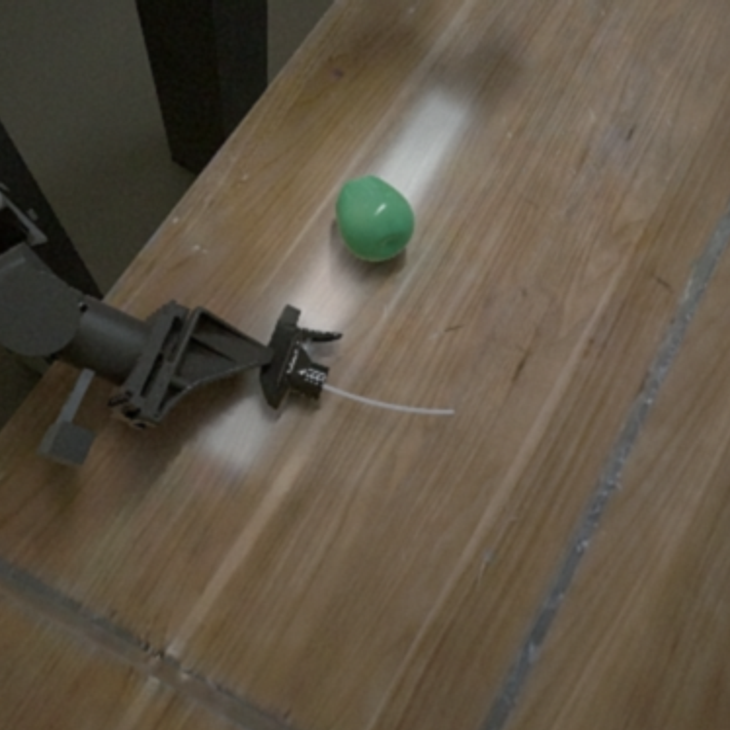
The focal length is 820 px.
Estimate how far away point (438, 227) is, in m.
0.801
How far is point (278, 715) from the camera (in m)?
0.668
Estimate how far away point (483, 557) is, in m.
0.731
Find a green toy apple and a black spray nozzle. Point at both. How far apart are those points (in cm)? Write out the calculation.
Green toy apple: pixel (373, 202), depth ≈ 71.8 cm
Black spray nozzle: pixel (289, 371), depth ≈ 70.6 cm
Offset in the image plane ≈ 16.5 cm
Depth offset = 71.8 - 70.6 = 1.2 cm
Total distance = √(offset in the image plane² + depth offset²) = √(16.5² + 1.2²) = 16.5 cm
